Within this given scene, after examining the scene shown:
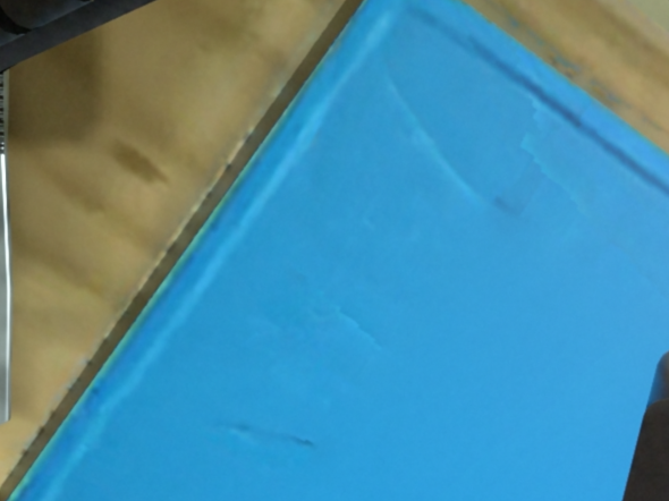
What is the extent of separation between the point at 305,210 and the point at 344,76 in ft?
0.088

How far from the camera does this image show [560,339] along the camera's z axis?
0.208 meters

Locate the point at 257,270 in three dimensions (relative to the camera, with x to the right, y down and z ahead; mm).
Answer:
(-15, 4, 202)

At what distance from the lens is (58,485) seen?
215mm

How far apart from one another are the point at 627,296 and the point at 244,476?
0.086 metres

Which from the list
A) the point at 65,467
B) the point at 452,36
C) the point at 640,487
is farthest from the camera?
the point at 65,467

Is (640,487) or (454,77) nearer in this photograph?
(640,487)

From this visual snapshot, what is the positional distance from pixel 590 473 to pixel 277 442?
0.215ft

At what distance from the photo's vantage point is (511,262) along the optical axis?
20.3 centimetres

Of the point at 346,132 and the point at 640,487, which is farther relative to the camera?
the point at 346,132

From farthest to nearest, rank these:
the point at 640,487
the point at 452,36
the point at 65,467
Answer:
the point at 65,467
the point at 452,36
the point at 640,487

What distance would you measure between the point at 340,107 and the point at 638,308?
7.2 centimetres

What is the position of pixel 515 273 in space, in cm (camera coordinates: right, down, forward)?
(3.6, 0.5, 20.3)

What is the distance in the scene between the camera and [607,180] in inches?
7.80

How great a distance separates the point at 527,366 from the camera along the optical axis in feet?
0.687

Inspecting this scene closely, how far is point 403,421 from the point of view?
0.697 feet

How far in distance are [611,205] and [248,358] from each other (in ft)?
0.254

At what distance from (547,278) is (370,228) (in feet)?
0.120

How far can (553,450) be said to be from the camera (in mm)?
215

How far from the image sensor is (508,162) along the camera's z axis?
0.197 meters

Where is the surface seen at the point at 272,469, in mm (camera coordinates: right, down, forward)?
(-13, 46, 215)

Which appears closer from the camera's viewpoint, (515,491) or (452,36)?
(452,36)

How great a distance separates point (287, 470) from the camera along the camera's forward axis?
0.706 feet
